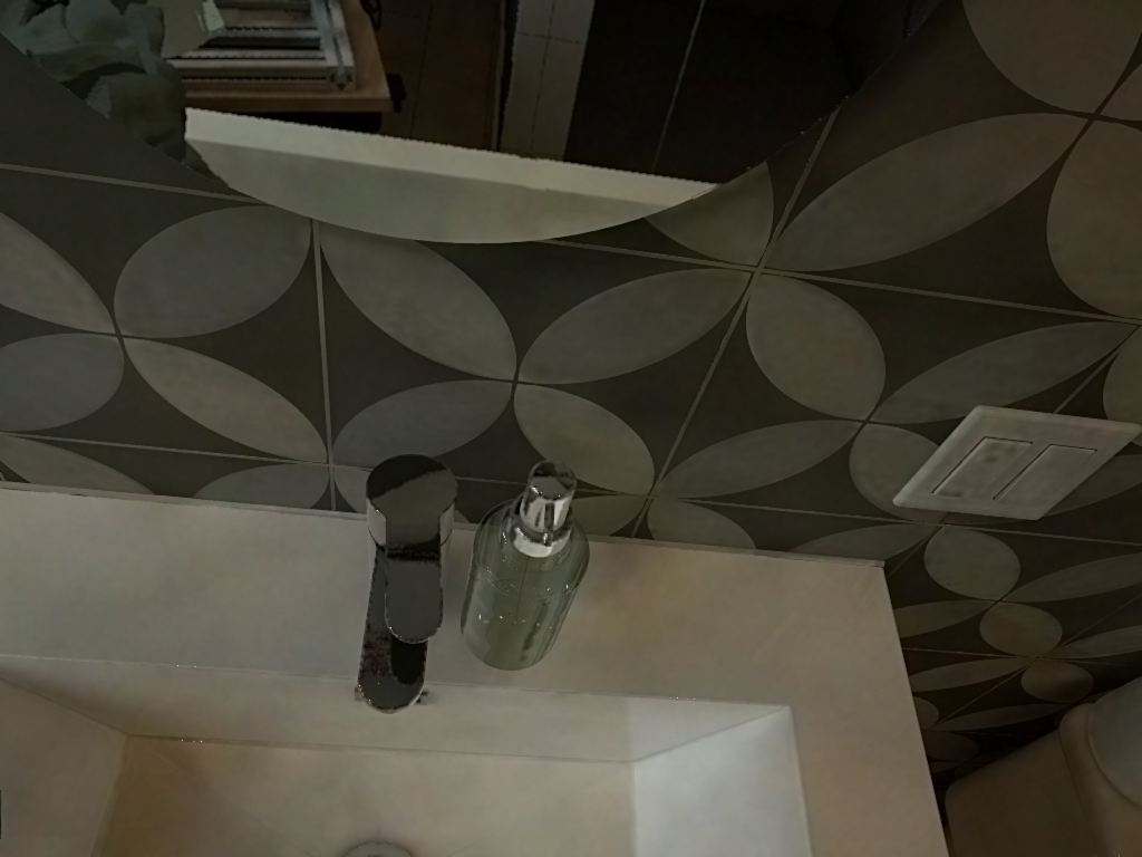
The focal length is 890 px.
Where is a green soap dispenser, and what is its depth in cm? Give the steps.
Position in the image: (534, 561)
Edge pixels: (473, 541), (578, 587)
Size in the image = sqrt((578 - 473)^2 + (587 - 541)^2) = 115 px
Actual size: about 6.8 cm
Distance from the camera = focal length * actual size / size in the image = 890 * 6.8 / 115 = 52.6 cm
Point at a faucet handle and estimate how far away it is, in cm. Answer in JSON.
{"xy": [408, 484], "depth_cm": 50.8}
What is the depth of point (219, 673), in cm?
57.7
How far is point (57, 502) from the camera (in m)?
0.619
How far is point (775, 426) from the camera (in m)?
0.566
